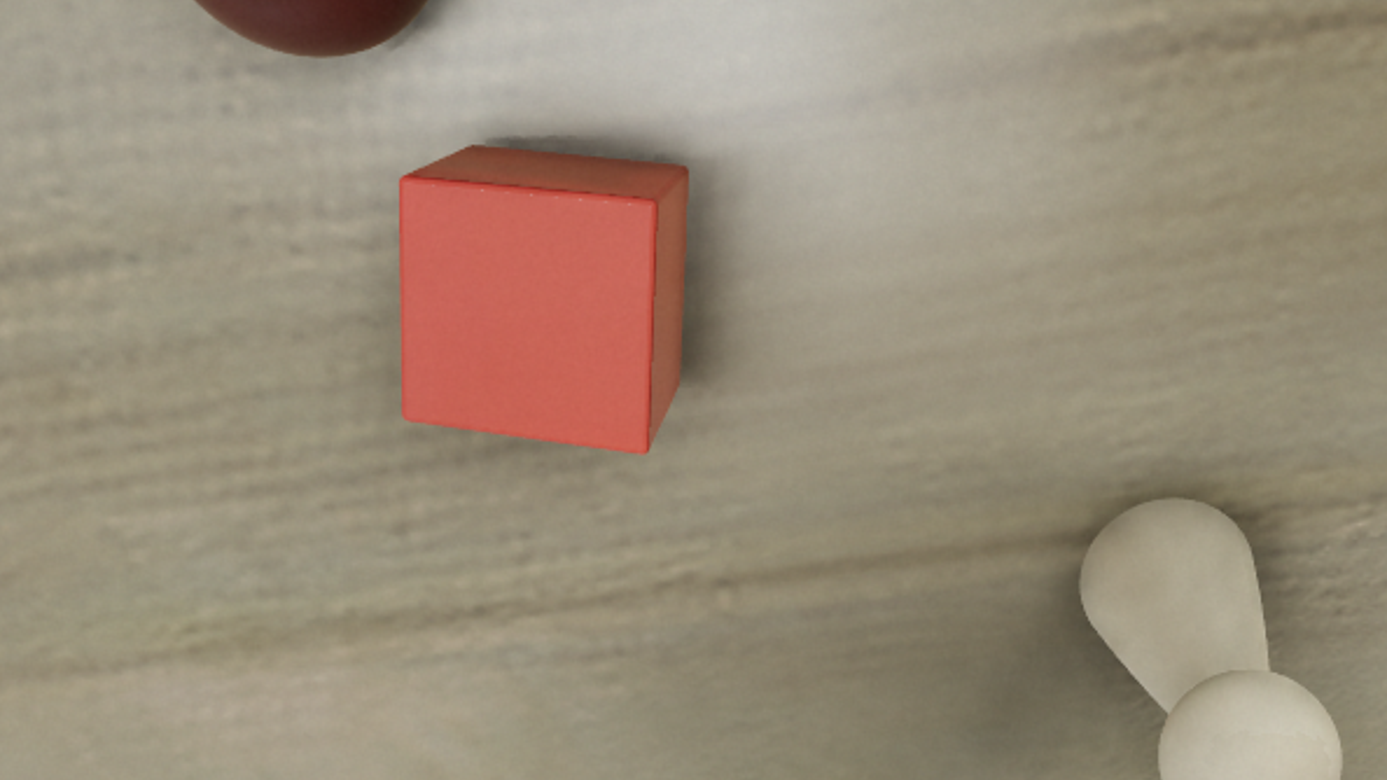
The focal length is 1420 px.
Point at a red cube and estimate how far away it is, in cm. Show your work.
Location: (547, 293)
Endpoints: (399, 284), (681, 311)
Size in the image = √((681 - 399)² + (311 - 284)²) = 283 px
True size ≈ 3.5 cm
Depth = focal length × true size / size in the image = 1420 × 3.5 / 283 = 17.6 cm
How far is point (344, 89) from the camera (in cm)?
18.0
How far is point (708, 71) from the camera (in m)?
0.179
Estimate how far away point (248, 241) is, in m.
0.188
